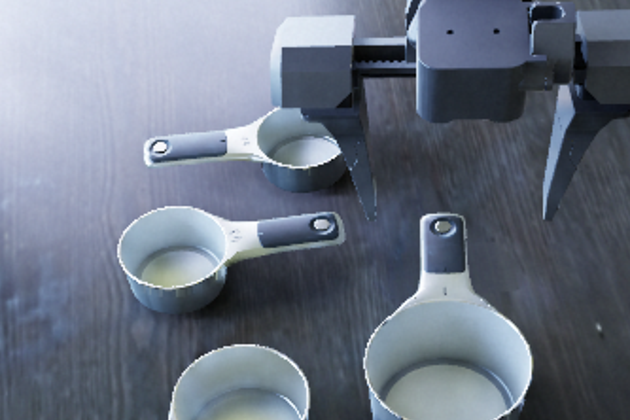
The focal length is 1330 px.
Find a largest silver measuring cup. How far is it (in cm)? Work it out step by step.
Position in the image: (468, 400)
Opposite edges: (388, 319), (531, 380)
Span in pixels = √((531 - 388)² + (380 - 319)²) = 155 px
True span ≈ 8.2 cm
Depth = focal length × true span / span in pixels = 1330 × 8.2 / 155 = 70.4 cm
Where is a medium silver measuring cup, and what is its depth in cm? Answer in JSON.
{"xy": [235, 403], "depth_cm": 74.2}
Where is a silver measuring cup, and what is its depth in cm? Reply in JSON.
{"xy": [290, 150], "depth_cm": 85.8}
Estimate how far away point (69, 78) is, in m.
0.919
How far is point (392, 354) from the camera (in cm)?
73.4
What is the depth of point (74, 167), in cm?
86.6
